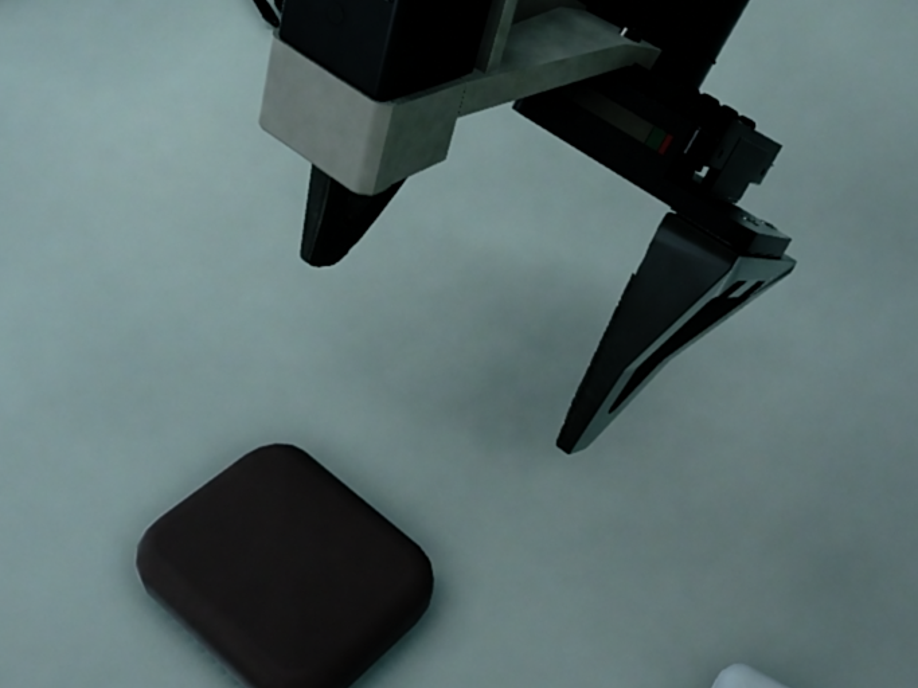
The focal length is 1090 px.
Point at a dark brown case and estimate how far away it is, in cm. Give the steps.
Position in the image: (339, 601)
Endpoints: (198, 487), (377, 661)
Span in the image = √((377 − 198)² + (661 − 487)²) = 250 px
True span ≈ 7.6 cm
Distance from the camera = focal length × true span / span in the image = 1090 × 7.6 / 250 = 33.1 cm
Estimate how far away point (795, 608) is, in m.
0.355
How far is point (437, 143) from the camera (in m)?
0.226
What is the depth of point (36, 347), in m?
0.388
